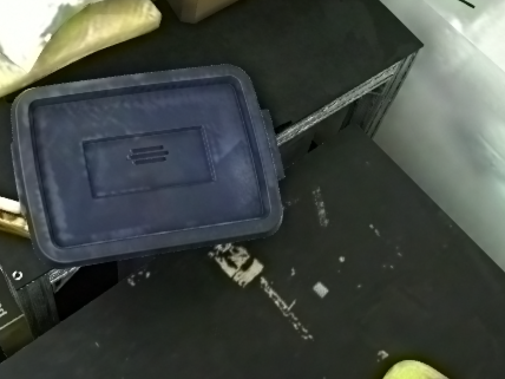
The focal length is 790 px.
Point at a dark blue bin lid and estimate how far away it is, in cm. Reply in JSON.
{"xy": [71, 149], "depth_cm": 113.0}
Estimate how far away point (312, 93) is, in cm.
126.0
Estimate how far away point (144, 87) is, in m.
1.176
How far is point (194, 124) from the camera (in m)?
1.183
